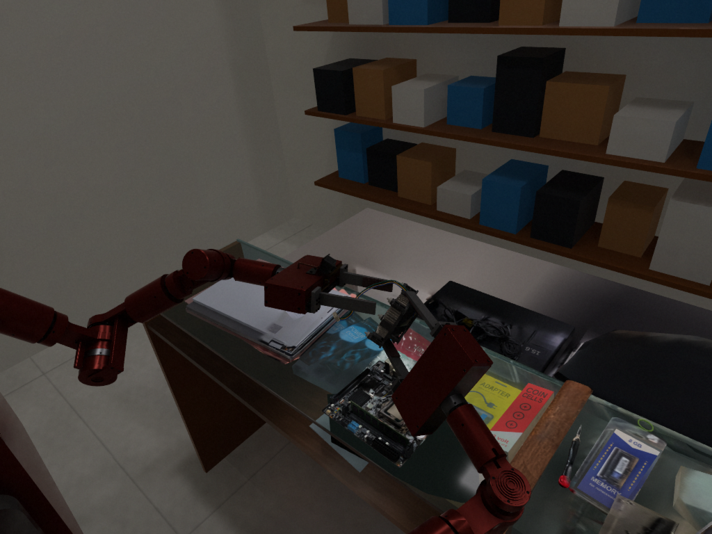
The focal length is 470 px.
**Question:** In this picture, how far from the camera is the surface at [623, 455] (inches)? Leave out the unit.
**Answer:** 29.4

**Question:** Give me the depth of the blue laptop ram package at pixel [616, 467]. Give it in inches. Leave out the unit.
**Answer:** 28.8

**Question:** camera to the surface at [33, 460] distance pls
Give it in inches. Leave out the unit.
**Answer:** 18.1

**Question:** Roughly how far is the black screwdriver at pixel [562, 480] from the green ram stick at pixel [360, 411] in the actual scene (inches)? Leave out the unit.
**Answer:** 13.2

